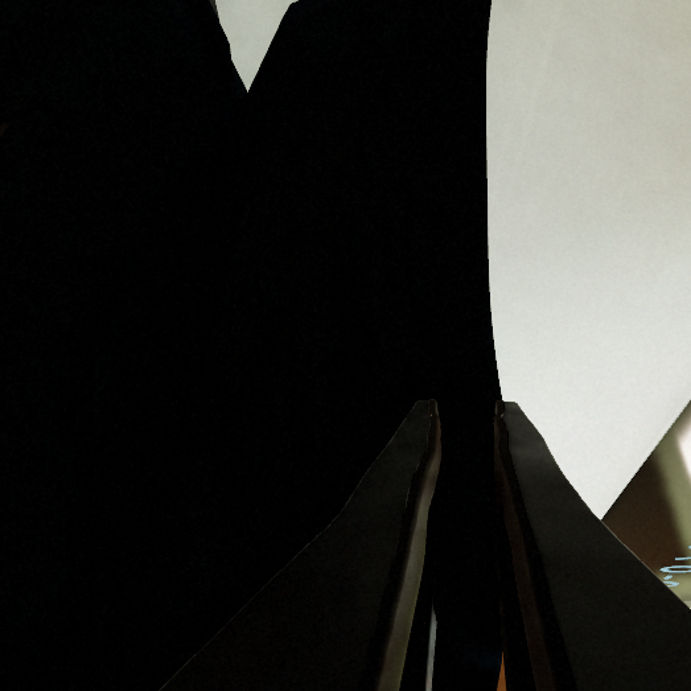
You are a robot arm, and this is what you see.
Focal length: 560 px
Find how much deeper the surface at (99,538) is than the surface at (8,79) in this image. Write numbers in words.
fifty-one millimetres
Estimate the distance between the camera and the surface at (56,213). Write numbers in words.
one hundred forty millimetres
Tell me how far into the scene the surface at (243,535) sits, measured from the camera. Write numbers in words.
one hundred twenty millimetres
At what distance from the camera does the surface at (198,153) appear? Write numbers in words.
two hundred one millimetres
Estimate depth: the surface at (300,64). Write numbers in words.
one hundred seventy millimetres
